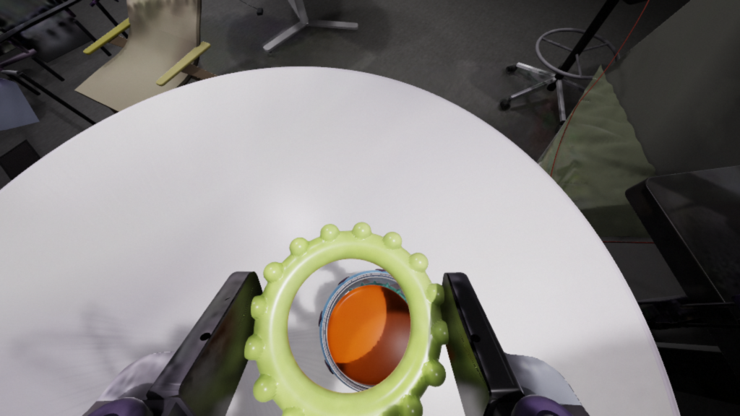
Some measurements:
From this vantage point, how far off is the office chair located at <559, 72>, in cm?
147.4
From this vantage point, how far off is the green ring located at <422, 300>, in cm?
8.4
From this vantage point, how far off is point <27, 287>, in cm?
31.9
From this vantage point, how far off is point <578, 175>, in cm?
102.2
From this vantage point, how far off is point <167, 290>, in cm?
31.1
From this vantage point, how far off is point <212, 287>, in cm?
31.1
